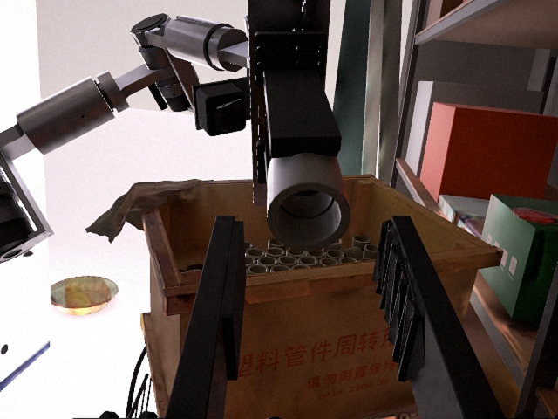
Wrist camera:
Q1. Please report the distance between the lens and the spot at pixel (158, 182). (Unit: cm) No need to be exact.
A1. 71 centimeters

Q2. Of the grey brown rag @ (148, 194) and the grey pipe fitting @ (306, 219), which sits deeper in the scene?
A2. the grey brown rag

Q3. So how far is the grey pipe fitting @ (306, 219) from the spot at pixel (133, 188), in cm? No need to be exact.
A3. 53 centimeters

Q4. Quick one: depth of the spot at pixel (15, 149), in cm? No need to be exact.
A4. 65 centimeters

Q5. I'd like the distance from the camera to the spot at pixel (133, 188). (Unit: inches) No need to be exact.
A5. 27 inches

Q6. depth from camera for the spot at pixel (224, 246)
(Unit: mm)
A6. 146 millimeters

